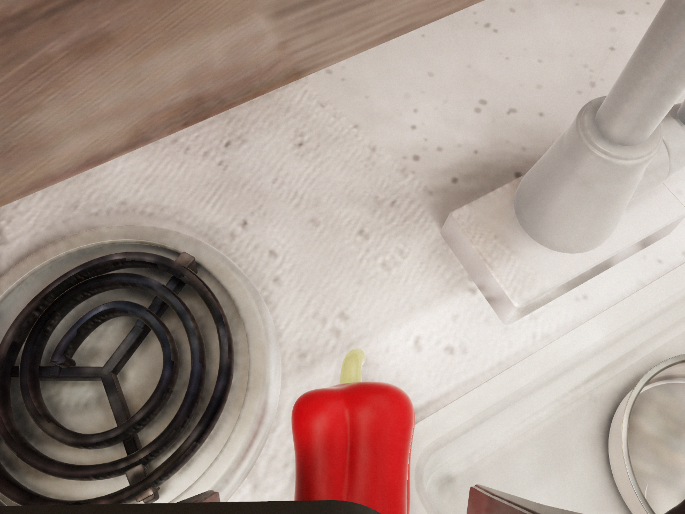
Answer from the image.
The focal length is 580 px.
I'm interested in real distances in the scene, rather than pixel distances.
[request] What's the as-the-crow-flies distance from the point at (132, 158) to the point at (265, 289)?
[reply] Estimated: 9.7 cm.
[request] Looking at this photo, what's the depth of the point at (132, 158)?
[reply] The point at (132, 158) sits about 28.1 cm away.
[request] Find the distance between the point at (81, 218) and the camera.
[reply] 26.7 cm.
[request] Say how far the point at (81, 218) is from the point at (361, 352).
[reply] It's about 14.7 cm.
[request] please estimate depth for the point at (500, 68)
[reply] Depth: 30.5 cm.
